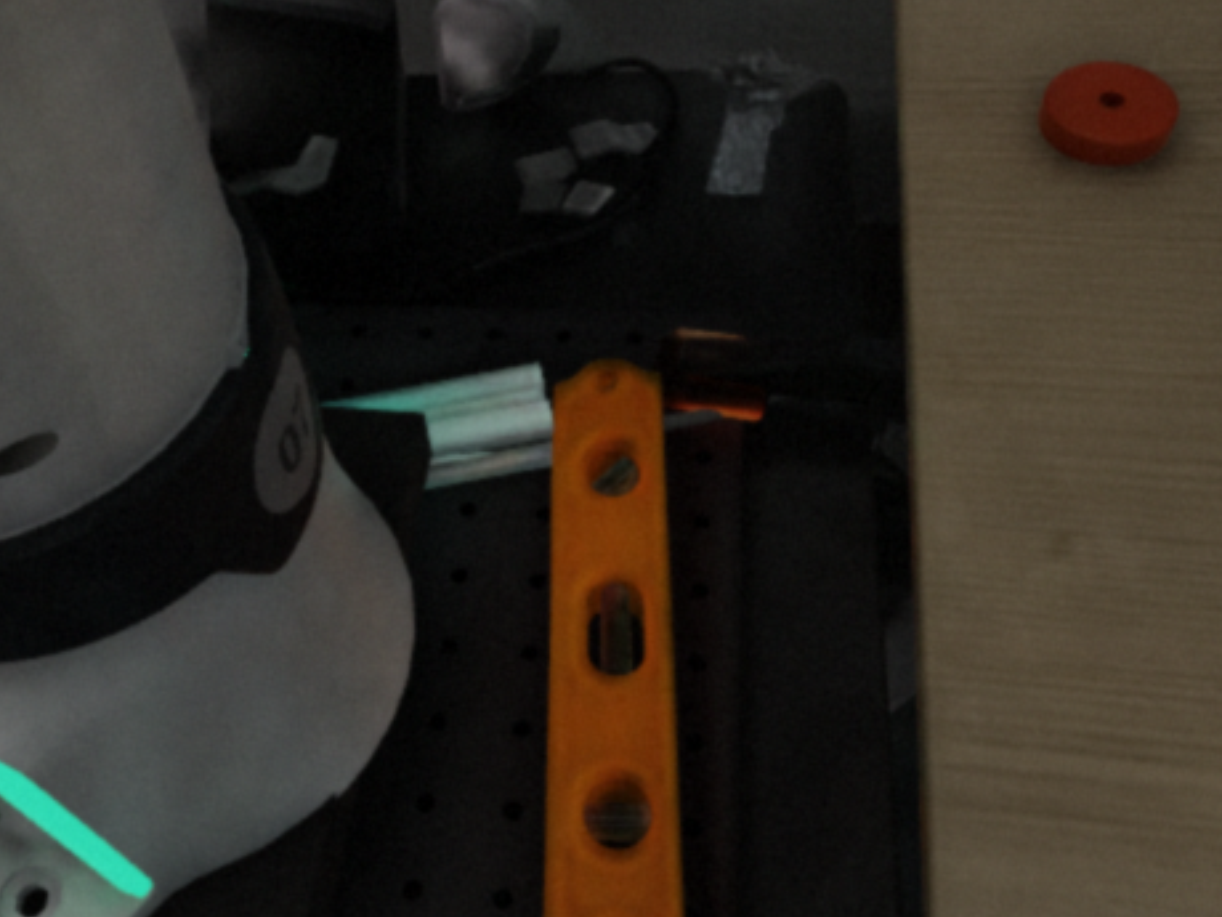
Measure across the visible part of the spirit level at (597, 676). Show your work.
True size ≈ 3.5 cm
Edges: (549, 676), (674, 676)
Size in the image = 674 - 549 = 125 px
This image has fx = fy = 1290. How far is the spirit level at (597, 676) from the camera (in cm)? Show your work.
Depth = focal length * true size / size in the image = 1290 * 3.5 / 125 = 36.1 cm
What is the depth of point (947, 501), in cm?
32.5
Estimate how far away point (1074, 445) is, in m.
0.33
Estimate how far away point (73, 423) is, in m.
0.21
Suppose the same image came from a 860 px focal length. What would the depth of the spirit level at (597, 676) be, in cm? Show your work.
Depth = focal length * true size / size in the image = 860 * 3.5 / 125 = 24.1 cm
